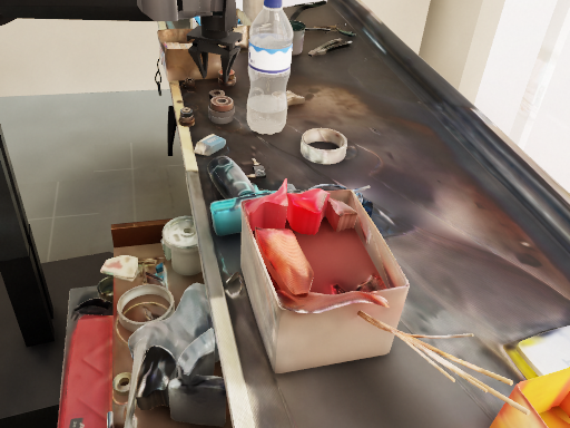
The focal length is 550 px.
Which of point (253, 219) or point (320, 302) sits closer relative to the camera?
point (320, 302)

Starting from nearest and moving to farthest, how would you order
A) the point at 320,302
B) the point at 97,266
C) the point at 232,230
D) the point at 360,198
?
the point at 320,302 < the point at 232,230 < the point at 360,198 < the point at 97,266

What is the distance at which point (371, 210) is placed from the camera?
0.905 meters

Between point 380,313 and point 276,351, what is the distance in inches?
5.03

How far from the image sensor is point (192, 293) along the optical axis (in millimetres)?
842

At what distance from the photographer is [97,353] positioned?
0.880m

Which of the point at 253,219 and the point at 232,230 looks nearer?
the point at 253,219

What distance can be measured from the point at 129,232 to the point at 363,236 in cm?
46.7

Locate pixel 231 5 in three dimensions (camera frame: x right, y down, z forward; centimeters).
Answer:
(-10.7, -41.3, 108.7)

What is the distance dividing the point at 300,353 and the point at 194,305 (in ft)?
0.786

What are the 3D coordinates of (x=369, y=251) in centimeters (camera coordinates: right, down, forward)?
(11.1, 4.9, 72.8)

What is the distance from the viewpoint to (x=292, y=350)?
63.7cm

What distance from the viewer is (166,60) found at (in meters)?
1.251

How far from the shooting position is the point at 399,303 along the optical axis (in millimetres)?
636

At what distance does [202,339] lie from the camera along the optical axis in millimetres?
758

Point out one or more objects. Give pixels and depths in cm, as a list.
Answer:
- cardboard box [311, 323]: 61.5 cm
- clear water bottle [271, 99]: 106.0 cm

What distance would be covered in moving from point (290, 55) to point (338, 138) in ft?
0.612

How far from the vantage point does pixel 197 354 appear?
0.731 m
